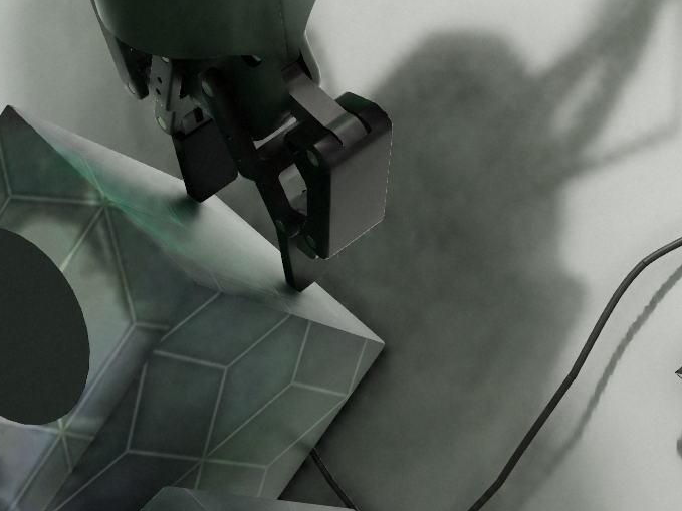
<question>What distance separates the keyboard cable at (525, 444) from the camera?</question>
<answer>435 millimetres</answer>
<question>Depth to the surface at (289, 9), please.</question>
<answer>365 millimetres</answer>
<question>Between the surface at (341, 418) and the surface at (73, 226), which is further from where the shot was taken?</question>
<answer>the surface at (341, 418)</answer>
